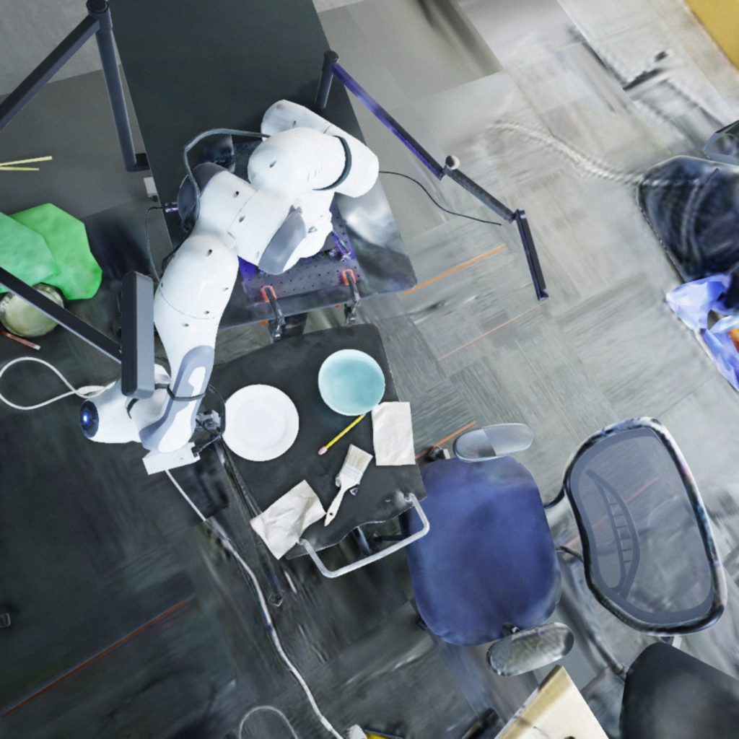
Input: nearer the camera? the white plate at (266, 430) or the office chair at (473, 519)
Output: the white plate
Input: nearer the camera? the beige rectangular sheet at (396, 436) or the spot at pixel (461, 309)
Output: the beige rectangular sheet at (396, 436)
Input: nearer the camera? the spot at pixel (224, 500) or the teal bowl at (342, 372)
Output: the teal bowl at (342, 372)
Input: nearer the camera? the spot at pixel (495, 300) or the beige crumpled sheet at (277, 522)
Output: the beige crumpled sheet at (277, 522)
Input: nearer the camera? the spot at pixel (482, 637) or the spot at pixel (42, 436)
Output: the spot at pixel (482, 637)
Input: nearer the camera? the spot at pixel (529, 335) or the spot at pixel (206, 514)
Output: the spot at pixel (206, 514)
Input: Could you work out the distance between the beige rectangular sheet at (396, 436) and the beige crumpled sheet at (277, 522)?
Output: about 0.37 m
